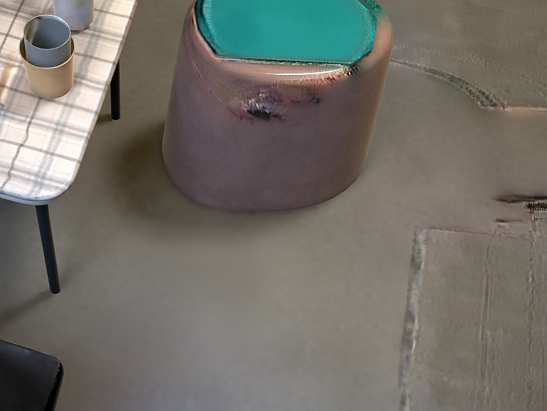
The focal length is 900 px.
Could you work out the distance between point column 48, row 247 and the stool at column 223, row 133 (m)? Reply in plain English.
About 0.41 m, straight-line.
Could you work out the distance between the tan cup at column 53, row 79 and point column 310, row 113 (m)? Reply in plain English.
About 0.52 m, straight-line.
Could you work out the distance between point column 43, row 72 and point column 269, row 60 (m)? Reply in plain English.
About 0.43 m, straight-line.
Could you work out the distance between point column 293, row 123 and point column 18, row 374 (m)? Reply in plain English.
About 0.73 m, straight-line.
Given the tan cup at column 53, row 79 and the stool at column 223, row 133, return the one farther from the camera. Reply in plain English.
Probably the stool.
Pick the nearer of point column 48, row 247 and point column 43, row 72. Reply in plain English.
Point column 43, row 72 is nearer the lens.
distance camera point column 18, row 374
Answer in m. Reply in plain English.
About 1.33 m.
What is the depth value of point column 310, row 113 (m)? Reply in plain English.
It's roughly 1.75 m from the lens.
